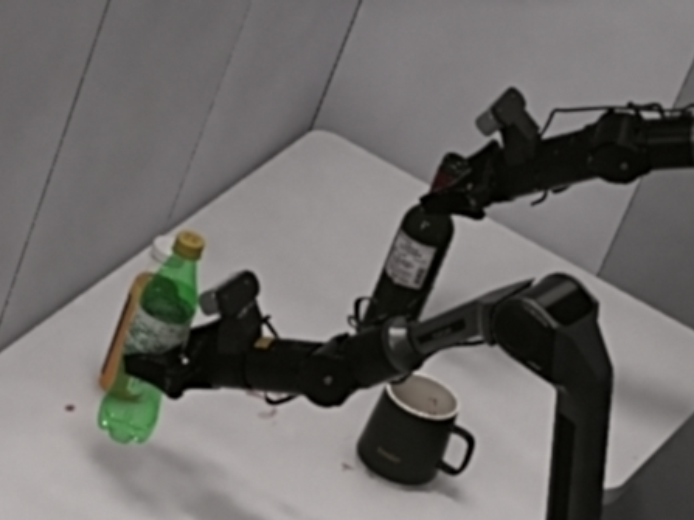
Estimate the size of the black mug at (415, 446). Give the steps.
Physical size ~ 12.2 cm
Opposite edges: (397, 484), (446, 385)
Apparent size = sqrt((446 - 397)**2 + (484 - 385)**2) = 110 px
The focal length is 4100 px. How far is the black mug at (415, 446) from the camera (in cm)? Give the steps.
Distance = focal length * physical size / apparent size = 4100 * 12.2 / 110 = 454.7 cm
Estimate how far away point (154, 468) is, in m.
4.311
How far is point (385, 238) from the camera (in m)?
4.833
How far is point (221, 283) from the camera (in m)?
4.126
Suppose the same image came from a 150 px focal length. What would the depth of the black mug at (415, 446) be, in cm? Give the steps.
Distance = focal length * physical size / apparent size = 150 * 12.2 / 110 = 16.6 cm
